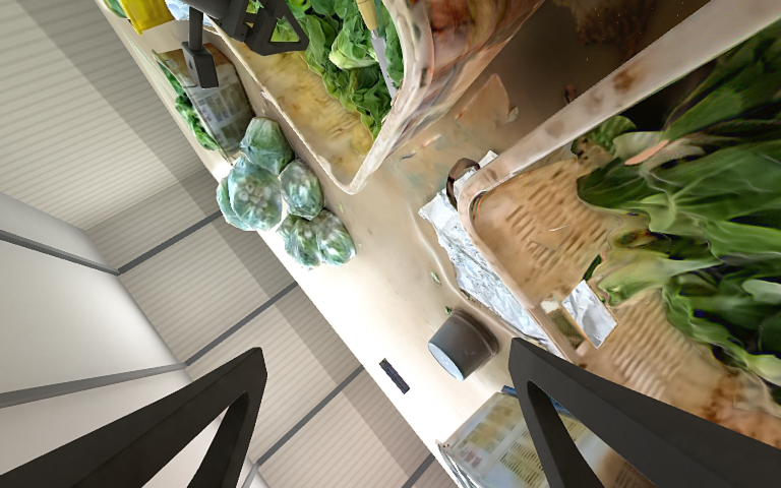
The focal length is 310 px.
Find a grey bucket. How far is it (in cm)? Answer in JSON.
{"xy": [466, 351], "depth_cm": 136.8}
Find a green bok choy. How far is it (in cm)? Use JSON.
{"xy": [341, 8], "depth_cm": 51.0}
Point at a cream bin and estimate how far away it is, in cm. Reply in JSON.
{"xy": [477, 32], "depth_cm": 38.1}
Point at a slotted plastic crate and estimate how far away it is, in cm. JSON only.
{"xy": [646, 354], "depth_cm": 42.1}
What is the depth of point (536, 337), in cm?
105.6
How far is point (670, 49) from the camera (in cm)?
15.6
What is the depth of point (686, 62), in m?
0.15
